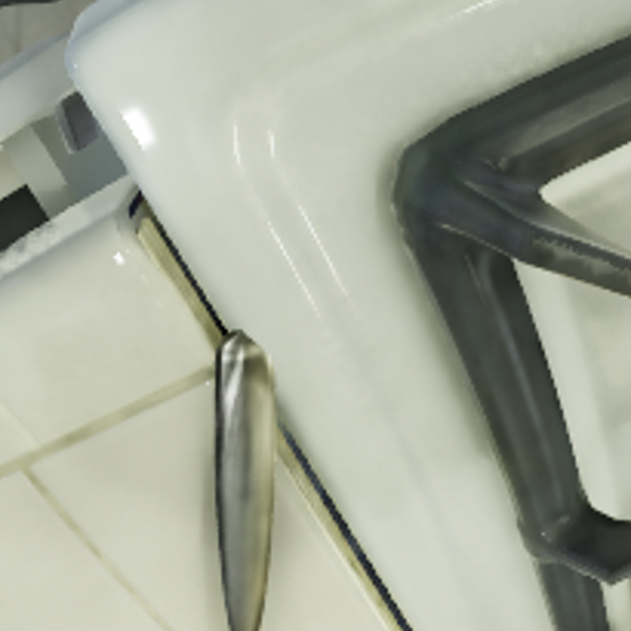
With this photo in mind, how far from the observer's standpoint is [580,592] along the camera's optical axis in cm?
19.0

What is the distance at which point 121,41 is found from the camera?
0.376 feet

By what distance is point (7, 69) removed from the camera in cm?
17.1

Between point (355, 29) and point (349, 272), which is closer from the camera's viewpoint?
point (355, 29)

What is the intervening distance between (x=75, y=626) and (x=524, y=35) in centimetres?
19.8

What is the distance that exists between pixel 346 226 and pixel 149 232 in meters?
0.042

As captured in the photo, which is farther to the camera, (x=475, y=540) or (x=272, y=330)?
(x=475, y=540)

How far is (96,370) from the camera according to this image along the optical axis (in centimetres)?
14.3

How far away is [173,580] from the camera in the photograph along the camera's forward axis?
0.173 meters

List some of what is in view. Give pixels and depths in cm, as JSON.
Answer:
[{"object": "fork", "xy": [250, 407], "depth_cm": 14.8}]

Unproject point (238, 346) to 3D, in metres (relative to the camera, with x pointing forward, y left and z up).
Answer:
(0.144, 0.017, -0.007)

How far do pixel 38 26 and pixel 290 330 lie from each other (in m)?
0.975

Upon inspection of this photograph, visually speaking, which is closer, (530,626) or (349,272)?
(349,272)

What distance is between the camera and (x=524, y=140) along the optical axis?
12.6cm

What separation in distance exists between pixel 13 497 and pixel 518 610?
0.163m

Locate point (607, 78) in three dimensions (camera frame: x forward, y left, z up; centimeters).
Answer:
(12.2, -6.0, 4.8)

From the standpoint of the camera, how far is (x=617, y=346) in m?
0.196

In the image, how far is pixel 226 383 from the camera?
14.6 centimetres
